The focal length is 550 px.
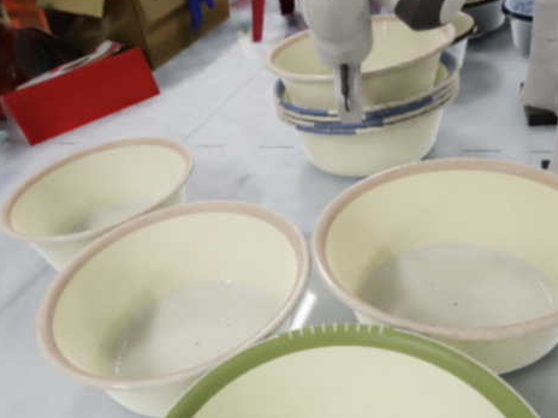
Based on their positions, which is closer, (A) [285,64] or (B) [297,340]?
(B) [297,340]

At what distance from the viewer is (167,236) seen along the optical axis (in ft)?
2.82

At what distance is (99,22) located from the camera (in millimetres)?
1940

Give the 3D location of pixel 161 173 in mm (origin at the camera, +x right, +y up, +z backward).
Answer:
(-241, 73, -1121)

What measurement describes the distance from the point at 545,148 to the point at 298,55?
52.3cm

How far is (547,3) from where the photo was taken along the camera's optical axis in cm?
104.8

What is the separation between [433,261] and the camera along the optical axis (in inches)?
33.10

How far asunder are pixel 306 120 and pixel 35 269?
582 millimetres

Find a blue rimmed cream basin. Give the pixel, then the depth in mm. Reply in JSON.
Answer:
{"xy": [364, 148], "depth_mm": 1018}

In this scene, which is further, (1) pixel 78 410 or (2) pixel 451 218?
(2) pixel 451 218

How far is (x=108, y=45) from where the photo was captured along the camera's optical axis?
1860 mm

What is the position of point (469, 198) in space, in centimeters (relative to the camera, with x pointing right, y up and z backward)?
(28.3, 1.5, -82.9)

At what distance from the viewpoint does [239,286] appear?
0.86m

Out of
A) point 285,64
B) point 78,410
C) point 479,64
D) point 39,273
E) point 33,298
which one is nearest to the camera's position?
point 78,410

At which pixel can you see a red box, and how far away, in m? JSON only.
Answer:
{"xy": [34, 105], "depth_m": 1.565}

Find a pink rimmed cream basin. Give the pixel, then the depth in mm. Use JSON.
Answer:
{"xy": [456, 224], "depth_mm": 849}

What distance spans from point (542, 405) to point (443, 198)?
32.6cm

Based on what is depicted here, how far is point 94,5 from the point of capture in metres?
1.77

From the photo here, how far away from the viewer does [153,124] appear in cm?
154.4

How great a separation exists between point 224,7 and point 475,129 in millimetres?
1564
